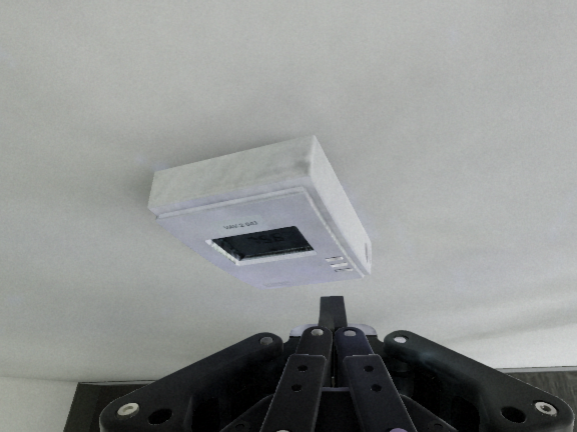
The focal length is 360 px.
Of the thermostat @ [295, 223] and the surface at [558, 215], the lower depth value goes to the thermostat @ [295, 223].
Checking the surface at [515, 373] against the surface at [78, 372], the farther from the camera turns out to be the surface at [78, 372].
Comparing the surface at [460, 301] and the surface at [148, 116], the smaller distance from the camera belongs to the surface at [148, 116].
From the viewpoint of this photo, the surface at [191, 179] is 16cm away.
